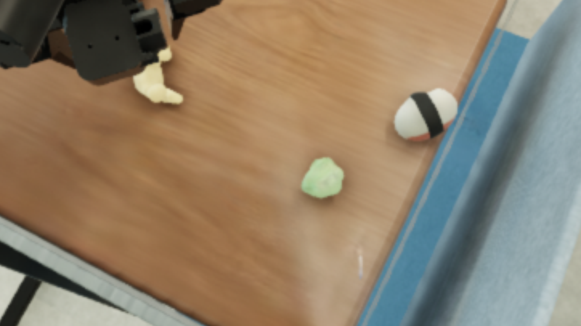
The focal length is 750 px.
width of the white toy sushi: 5.3 cm
